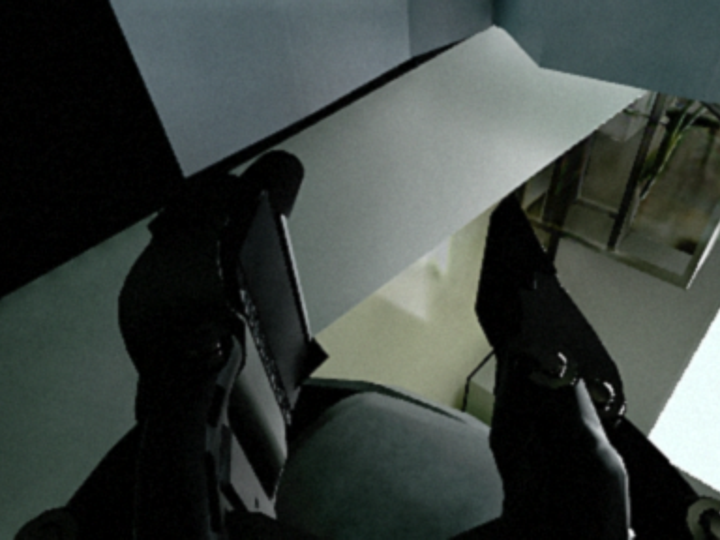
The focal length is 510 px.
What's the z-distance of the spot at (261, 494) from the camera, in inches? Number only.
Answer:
3.6
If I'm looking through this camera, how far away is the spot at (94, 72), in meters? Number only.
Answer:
0.159
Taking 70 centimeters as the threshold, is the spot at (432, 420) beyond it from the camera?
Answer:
No
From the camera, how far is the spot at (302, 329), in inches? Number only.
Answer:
5.1
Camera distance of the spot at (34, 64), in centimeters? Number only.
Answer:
14.8
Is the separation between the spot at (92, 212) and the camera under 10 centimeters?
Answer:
No
